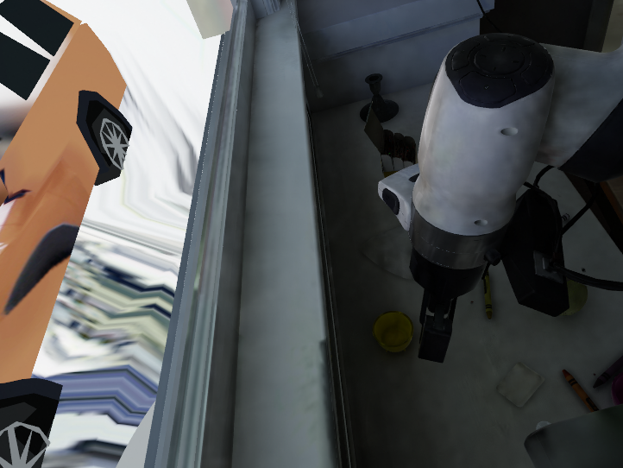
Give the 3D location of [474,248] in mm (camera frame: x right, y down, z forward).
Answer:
(138, 12, 371)

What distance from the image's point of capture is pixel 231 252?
1.406 ft

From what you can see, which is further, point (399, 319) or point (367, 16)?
point (367, 16)

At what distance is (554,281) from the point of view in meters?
0.38

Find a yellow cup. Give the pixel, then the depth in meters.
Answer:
[395,326], 0.669 meters

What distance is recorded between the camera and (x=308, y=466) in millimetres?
312

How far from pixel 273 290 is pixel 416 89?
2.754 ft

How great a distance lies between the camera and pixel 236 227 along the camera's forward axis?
18.21 inches

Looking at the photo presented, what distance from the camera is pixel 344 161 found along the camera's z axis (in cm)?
97.5

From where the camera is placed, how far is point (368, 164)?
947mm

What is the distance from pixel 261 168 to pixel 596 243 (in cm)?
53.7

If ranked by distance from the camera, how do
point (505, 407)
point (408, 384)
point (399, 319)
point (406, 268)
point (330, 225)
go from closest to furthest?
point (505, 407) → point (408, 384) → point (399, 319) → point (406, 268) → point (330, 225)

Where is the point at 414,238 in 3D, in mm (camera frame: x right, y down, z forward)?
(96, 4, 405)

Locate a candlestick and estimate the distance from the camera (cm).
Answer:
(390,107), 104.4 cm

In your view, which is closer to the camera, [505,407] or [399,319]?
[505,407]

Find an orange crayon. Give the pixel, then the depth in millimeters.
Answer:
(574, 383), 551 millimeters

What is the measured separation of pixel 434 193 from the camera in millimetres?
351

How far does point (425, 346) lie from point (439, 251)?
4.73 inches

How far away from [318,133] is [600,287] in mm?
808

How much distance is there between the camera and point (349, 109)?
110.6 centimetres
